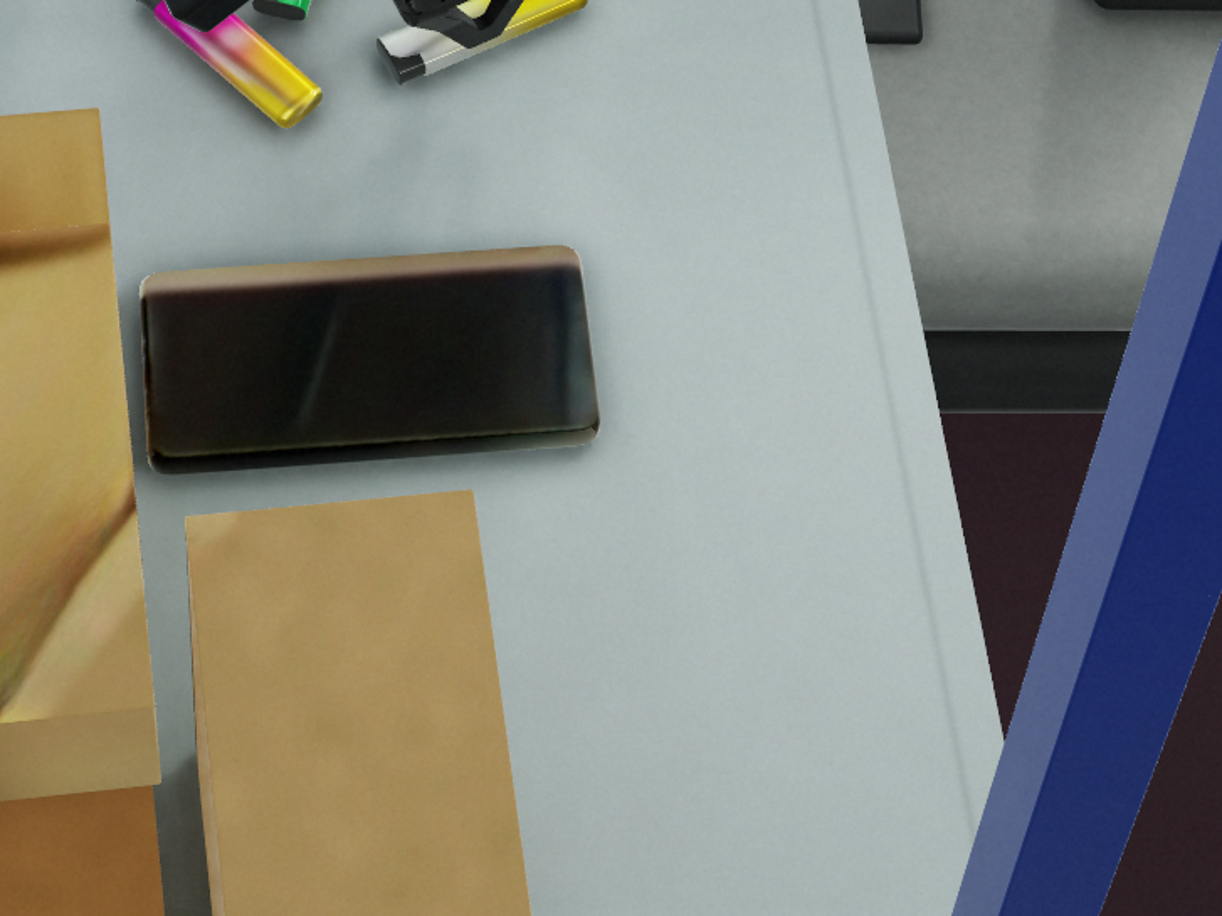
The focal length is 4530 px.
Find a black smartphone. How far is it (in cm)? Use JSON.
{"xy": [515, 338], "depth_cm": 162.9}
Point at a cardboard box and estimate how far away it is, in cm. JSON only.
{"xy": [325, 723], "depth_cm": 137.2}
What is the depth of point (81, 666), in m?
1.36
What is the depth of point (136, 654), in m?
1.37
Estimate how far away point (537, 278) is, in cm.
164.3
